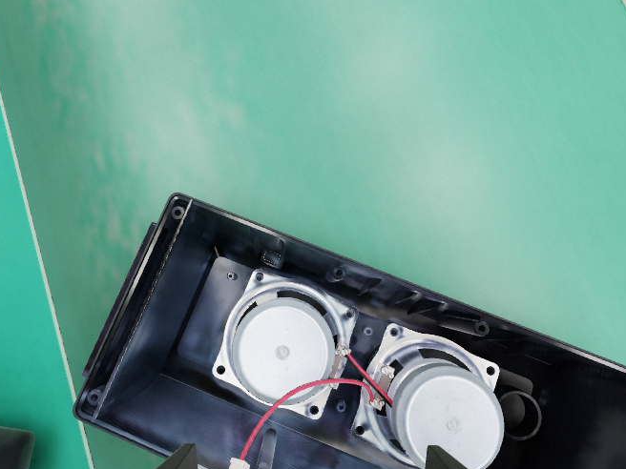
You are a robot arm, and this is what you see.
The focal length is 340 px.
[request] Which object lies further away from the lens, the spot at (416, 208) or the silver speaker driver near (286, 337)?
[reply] Farther: the spot at (416, 208)
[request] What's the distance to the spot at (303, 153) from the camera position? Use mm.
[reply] Somewhere near 213 mm.
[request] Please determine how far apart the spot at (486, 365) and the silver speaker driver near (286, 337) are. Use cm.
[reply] It comes to 11.0 cm.
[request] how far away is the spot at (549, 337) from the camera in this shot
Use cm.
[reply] Its depth is about 13.5 cm.
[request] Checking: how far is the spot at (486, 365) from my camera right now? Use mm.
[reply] Roughly 181 mm from the viewpoint.
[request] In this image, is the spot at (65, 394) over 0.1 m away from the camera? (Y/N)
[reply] Y
